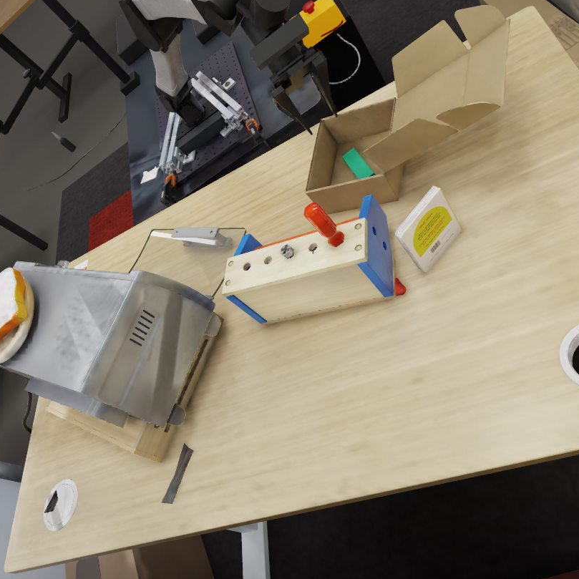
[request] What is the distance between the camera and the point at (x=399, y=244)? Tell me briefly.
[reply] 86.4 centimetres from the camera.
[request] Let me know the depth of the cardboard box located at (x=456, y=75). Tell me briefly.
[reply] Depth: 81.7 centimetres.
[request] Need to know the nearer one: the point at (x=393, y=35) or the point at (x=240, y=504). Tell me briefly.
[reply] Going with the point at (x=240, y=504).
